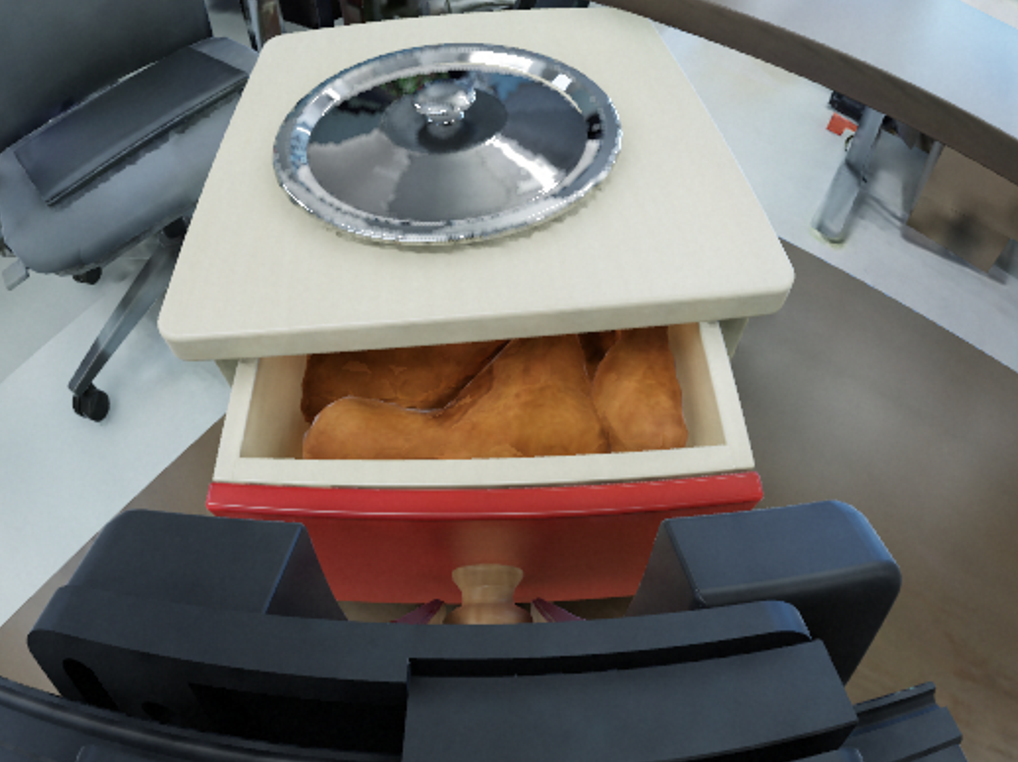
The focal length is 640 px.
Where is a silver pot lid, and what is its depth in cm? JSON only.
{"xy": [443, 146], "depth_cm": 16.3}
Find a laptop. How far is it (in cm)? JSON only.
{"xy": [169, 103], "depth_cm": 84.2}
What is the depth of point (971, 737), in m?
0.14
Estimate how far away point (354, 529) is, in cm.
12.2
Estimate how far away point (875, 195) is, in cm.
136.2
